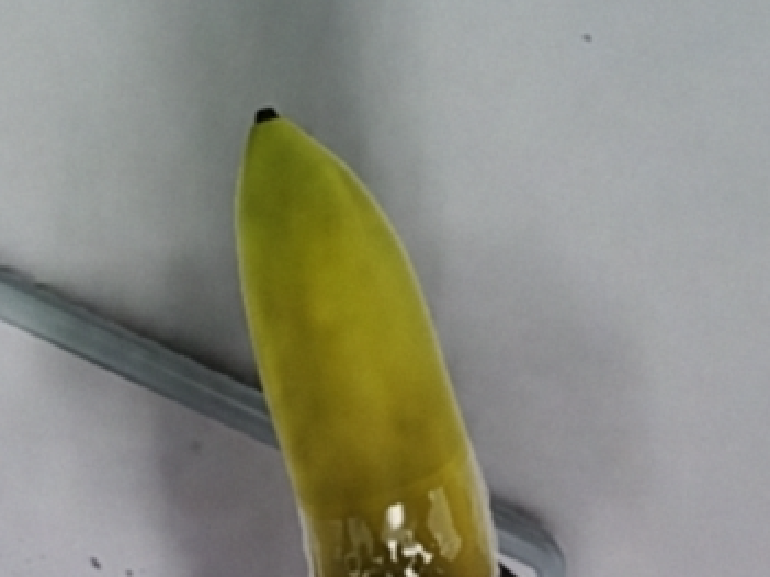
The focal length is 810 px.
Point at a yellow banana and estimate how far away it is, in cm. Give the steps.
Position in the image: (420, 571)
Endpoints: (274, 426), (454, 396)
Size in the image = √((454 − 274)² + (426 − 396)²) = 182 px
Physical size ≈ 3.3 cm
Distance = focal length × physical size / size in the image = 810 × 3.3 / 182 = 14.7 cm
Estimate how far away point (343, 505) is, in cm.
14.0
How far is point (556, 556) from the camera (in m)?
0.23
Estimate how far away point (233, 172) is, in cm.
22.6
